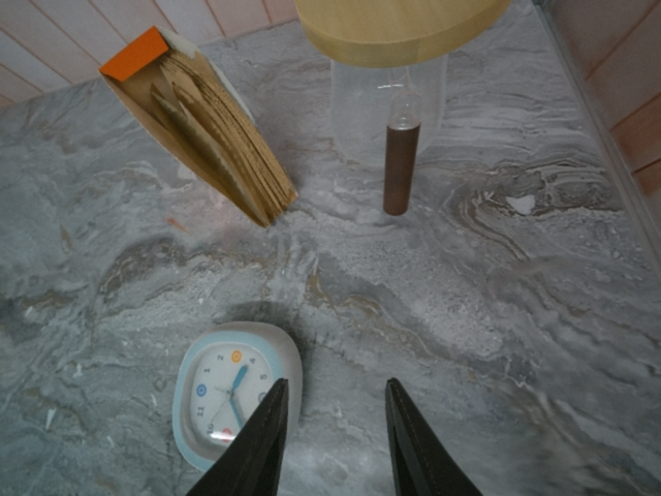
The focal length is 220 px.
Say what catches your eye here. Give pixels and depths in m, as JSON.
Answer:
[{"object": "brown coffee filters", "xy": [191, 135], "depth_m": 0.191}, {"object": "brown paper filters", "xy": [211, 128], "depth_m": 0.176}]

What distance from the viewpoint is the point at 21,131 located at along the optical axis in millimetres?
365

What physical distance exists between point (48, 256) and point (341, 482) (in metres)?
0.42

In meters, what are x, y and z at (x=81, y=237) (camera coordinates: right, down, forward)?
(-0.318, -0.014, 0.278)

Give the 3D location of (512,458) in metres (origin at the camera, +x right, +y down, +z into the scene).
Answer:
(0.124, 0.143, 0.149)

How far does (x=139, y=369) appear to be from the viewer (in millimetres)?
218

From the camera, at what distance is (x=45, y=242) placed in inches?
11.36

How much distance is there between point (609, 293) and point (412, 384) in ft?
0.52

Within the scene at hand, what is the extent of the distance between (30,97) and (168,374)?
56.6 centimetres

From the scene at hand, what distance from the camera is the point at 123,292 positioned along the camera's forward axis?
24.5 centimetres

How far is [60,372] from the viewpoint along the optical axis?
0.23 m

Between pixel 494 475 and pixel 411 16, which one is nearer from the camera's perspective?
pixel 411 16

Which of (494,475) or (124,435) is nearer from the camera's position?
(494,475)

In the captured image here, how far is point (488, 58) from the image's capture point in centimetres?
22.8

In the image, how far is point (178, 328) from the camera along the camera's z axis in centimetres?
22.1

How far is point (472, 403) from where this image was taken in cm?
16.0

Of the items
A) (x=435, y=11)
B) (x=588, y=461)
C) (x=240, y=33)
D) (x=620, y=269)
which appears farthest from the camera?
(x=240, y=33)

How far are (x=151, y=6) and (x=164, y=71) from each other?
0.798ft
